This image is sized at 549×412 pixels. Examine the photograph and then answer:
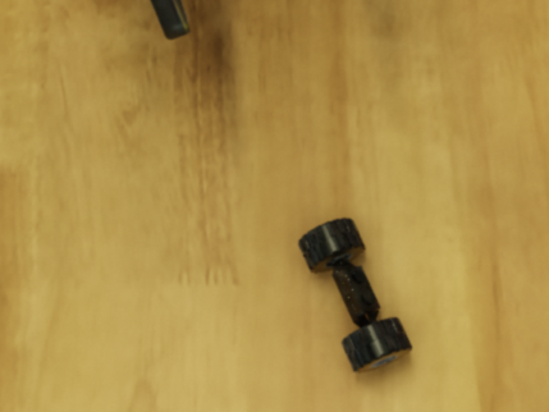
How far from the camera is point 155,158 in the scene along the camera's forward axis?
352 mm

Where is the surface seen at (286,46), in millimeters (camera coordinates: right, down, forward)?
(4, -62, 364)

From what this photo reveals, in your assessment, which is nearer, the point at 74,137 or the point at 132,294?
the point at 132,294

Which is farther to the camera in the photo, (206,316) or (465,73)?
(465,73)

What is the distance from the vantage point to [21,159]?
0.356 m

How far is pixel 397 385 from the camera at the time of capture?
31.7cm

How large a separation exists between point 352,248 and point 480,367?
0.058 metres

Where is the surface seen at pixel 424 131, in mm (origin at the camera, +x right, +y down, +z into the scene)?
(55, -28, 347)

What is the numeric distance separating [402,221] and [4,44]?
17.6cm

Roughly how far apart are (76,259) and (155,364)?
50mm

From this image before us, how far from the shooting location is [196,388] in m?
0.321

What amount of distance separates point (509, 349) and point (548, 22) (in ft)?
0.414

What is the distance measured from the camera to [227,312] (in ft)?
1.081

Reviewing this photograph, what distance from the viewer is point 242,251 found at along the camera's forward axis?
337 mm

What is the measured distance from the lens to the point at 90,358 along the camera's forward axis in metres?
0.327

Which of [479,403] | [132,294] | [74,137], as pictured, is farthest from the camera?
[74,137]

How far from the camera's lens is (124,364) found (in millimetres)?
326

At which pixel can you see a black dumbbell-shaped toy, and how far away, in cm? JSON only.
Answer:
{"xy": [374, 348], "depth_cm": 30.2}
